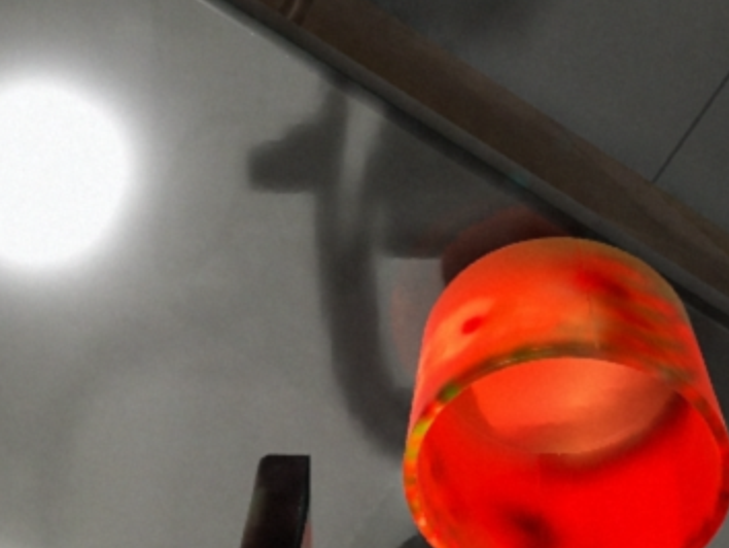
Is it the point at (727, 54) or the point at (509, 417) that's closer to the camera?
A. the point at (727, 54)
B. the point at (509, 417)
B.
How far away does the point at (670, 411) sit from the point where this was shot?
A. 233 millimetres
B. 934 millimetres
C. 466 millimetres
A.
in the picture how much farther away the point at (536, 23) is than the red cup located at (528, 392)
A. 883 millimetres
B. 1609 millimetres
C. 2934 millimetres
A.
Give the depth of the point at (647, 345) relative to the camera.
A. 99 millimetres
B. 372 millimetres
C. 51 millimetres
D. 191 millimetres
D.
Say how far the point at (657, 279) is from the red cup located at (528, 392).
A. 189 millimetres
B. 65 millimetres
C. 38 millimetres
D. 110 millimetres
C.
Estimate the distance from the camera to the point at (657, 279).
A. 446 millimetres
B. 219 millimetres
B.
